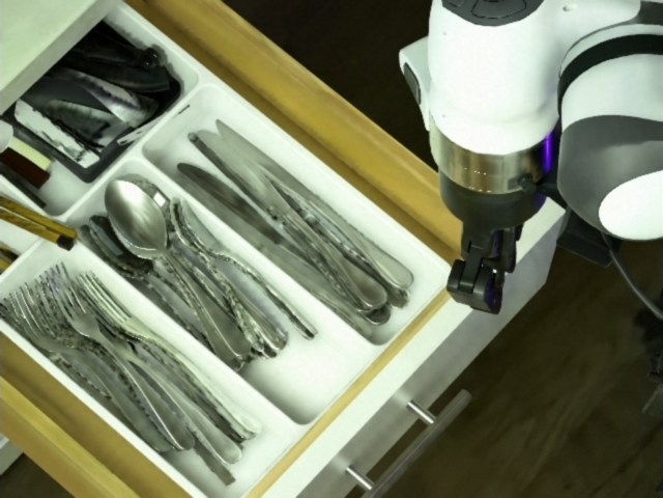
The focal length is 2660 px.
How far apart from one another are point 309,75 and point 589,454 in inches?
35.18

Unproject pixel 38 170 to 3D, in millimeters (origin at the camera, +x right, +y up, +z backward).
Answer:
(-247, 66, -2248)

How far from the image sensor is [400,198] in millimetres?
2244

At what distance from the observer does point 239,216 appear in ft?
7.351

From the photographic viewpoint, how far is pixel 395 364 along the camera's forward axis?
2.093 m

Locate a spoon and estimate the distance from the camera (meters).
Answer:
(250, 327), 2.185 meters

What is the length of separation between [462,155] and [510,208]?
2.86 inches

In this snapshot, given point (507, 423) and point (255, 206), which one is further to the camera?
point (507, 423)

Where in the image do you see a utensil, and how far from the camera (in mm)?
[178, 431], 2154 mm

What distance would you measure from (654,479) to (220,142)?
0.896m

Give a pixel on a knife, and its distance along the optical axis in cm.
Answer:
(345, 289), 221.2 cm

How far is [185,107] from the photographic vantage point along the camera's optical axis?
224.5 cm

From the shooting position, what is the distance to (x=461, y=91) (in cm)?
167.2

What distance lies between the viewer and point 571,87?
1653mm

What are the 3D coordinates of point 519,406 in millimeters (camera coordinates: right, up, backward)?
(211, -176, -2989)

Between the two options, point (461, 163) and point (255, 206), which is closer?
point (461, 163)

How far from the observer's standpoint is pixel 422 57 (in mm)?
1786

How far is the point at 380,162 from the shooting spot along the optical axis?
7.273ft

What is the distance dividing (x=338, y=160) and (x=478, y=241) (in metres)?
0.473
